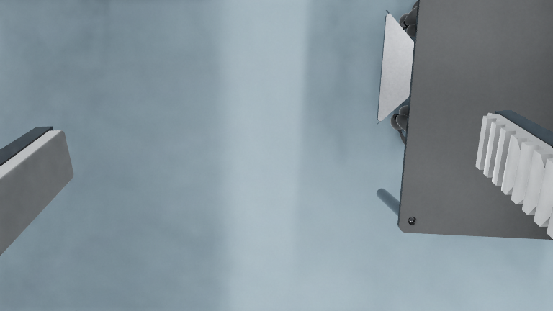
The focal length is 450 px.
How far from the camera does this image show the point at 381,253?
100.7 cm

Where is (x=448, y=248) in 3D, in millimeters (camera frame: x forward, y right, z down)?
(1007, 387, 209)

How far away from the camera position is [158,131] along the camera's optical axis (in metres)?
0.963

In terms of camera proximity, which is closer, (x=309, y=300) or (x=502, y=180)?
(x=502, y=180)

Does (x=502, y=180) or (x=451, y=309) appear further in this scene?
(x=451, y=309)

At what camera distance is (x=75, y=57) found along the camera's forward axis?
3.085 ft

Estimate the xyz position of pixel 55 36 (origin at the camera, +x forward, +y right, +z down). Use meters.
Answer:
(0.934, -0.461, -0.248)

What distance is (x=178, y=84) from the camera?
95.1 centimetres

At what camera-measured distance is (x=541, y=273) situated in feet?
3.338

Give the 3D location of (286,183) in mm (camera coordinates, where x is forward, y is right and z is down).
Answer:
(982, 21, 61)

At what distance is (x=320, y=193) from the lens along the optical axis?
0.986m

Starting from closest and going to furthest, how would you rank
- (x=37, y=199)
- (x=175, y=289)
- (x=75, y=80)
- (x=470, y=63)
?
1. (x=37, y=199)
2. (x=470, y=63)
3. (x=75, y=80)
4. (x=175, y=289)

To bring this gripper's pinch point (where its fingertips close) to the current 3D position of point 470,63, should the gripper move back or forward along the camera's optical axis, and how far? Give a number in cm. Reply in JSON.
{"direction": "forward", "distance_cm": 53.0}

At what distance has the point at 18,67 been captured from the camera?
3.089ft

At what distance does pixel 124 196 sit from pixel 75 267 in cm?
19.9

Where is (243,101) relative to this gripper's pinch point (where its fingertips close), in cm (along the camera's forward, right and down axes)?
(85.6, -7.0, -11.4)

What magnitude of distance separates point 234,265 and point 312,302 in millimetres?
199

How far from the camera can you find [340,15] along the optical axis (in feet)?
3.069

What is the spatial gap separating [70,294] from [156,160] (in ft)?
1.205

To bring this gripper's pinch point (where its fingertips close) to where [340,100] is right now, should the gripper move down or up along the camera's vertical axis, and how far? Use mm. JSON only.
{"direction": "up", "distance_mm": 116}

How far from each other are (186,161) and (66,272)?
37.2 cm

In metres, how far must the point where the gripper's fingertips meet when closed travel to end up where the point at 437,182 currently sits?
0.601

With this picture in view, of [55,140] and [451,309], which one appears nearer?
[55,140]

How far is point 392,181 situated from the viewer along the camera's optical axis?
985 millimetres

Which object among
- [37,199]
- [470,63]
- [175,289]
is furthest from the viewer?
[175,289]

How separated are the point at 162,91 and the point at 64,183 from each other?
888mm

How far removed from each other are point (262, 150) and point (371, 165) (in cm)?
24.1
